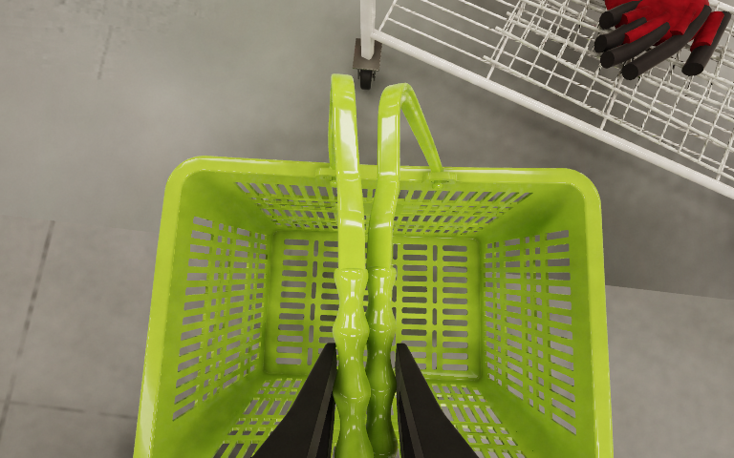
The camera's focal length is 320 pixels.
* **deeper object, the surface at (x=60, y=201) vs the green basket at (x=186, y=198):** the surface at (x=60, y=201)
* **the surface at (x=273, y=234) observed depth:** 0.43 m
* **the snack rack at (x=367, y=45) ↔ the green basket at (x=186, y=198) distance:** 0.35 m
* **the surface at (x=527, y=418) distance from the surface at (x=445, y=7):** 0.63 m
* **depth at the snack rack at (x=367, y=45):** 0.46 m
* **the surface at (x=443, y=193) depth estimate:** 0.53 m
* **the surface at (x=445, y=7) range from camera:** 0.57 m
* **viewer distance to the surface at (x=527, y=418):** 0.31 m
